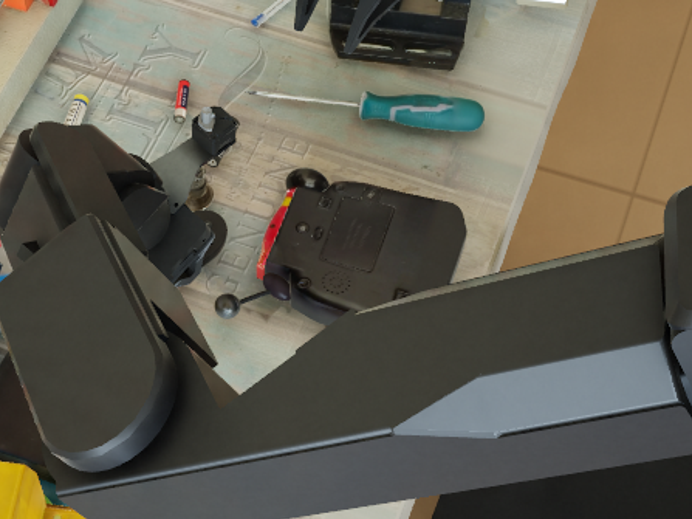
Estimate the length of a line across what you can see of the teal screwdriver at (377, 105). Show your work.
Real size ≈ 20.6 cm
Endpoints: (249, 93), (484, 116)
Size in pixels = √((484 - 249)² + (116 - 93)²) = 236 px
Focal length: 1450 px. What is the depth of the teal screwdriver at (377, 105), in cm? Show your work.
Depth = focal length · real size / size in pixels = 1450 · 20.6 / 236 = 126.6 cm
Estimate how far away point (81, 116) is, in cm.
128.8
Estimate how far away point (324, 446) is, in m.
0.683
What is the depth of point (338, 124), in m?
1.285
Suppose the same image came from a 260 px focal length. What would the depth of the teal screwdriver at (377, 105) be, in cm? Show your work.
Depth = focal length · real size / size in pixels = 260 · 20.6 / 236 = 22.7 cm
